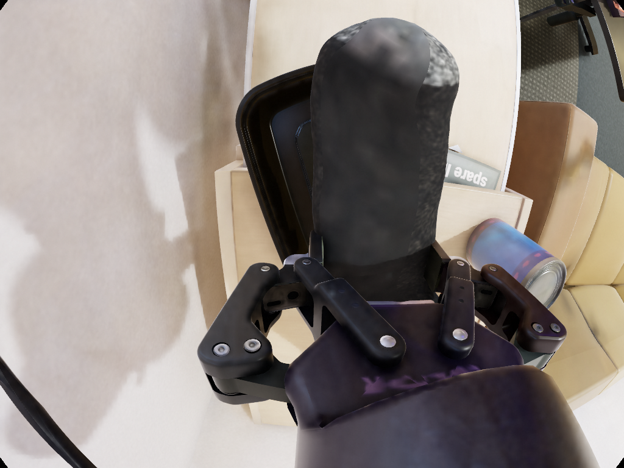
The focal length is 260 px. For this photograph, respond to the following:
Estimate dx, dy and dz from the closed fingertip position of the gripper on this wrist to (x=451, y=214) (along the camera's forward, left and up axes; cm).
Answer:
(10.8, -12.4, 2.7)

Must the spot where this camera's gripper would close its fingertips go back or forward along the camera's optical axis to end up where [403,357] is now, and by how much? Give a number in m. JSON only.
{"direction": "back", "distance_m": 0.098}

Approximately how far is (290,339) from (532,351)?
32.7cm

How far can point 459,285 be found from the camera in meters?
0.094

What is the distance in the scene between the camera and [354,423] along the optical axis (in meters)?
0.040

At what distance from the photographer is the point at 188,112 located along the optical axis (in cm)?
32.7

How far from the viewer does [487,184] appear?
0.951ft

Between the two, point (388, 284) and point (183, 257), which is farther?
point (183, 257)

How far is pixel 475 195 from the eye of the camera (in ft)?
0.877

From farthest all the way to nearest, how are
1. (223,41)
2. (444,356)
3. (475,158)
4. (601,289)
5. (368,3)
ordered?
(601,289), (223,41), (475,158), (368,3), (444,356)

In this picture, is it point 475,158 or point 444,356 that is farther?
point 475,158

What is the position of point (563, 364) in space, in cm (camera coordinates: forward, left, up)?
(42.5, -69.0, -35.7)

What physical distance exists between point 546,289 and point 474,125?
0.686 ft

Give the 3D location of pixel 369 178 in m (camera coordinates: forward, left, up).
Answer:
(0.126, -0.028, 0.027)

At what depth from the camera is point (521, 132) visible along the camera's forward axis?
36.7 centimetres

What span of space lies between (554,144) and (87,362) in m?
0.670

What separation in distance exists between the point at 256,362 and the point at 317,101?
109 millimetres

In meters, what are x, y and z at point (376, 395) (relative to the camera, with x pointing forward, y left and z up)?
(0.060, -0.017, -0.043)

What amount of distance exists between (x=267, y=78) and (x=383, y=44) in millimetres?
210

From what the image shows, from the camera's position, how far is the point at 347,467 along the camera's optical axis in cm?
3.2

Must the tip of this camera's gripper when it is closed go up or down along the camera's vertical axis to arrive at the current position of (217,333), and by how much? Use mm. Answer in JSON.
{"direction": "down", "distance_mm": 28}

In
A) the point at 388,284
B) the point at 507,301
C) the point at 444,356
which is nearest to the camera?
the point at 444,356

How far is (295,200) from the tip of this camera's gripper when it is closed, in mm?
123

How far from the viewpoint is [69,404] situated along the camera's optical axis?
122 mm

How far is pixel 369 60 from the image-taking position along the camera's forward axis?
0.295ft

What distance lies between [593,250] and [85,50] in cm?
140.4

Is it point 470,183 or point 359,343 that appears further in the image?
point 470,183
